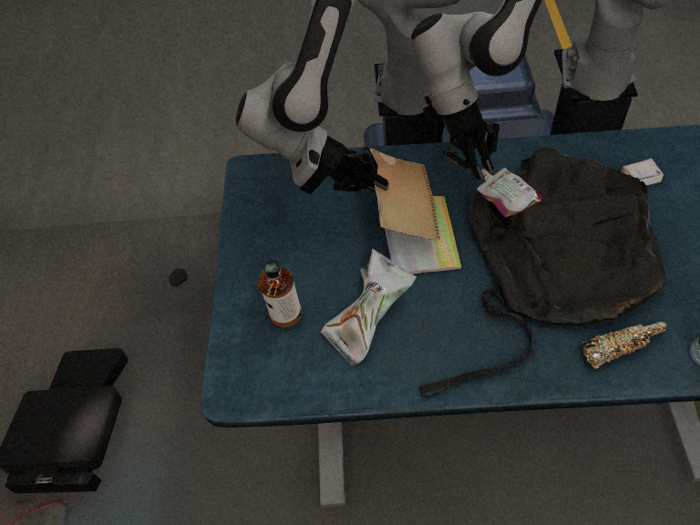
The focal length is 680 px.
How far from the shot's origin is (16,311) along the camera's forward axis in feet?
7.879

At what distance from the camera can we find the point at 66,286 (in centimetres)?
245.0

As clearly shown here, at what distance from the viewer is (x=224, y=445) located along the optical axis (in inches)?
81.21

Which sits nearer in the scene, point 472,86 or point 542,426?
point 472,86

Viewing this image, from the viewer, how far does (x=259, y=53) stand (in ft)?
10.382

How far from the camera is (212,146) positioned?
2.823 m

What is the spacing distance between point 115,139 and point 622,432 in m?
2.250

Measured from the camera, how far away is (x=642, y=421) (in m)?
2.021

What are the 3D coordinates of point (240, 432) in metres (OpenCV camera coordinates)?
(-0.337, 0.522, 2.083)

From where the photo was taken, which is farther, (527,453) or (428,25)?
(527,453)

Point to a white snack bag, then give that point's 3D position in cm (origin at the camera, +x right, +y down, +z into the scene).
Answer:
(356,320), at (1.4, 11.5, 135.4)

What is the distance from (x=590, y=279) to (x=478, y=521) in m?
0.844

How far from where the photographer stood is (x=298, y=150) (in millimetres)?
1337

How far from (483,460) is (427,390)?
2.579 ft

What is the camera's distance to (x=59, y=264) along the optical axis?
2511 millimetres

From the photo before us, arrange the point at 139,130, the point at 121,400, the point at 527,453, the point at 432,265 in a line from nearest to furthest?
the point at 432,265 < the point at 527,453 < the point at 121,400 < the point at 139,130

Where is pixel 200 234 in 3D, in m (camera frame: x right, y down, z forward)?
(-0.560, -0.104, 2.551)

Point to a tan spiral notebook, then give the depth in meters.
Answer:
(401,200), 1.459 meters

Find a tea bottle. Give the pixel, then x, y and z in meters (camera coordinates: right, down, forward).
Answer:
(289, 308), at (-0.121, 0.092, 1.360)

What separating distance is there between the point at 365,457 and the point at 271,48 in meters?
2.005

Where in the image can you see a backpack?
(556, 251)
